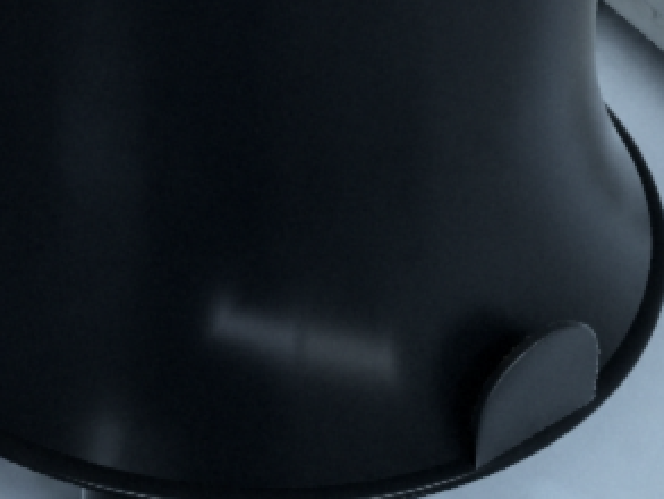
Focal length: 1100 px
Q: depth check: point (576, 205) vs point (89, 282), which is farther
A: I think point (576, 205).
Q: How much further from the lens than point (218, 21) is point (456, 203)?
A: Around 26 mm deeper.
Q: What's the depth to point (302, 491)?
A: That's 164 mm.
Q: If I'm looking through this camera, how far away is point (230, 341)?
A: It's 162 mm away.
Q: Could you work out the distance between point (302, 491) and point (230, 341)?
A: They're about 25 mm apart.
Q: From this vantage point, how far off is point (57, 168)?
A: Approximately 154 mm.
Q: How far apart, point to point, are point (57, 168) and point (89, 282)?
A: About 18 mm, straight-line.
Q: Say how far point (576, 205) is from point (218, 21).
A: It comes to 77 mm.
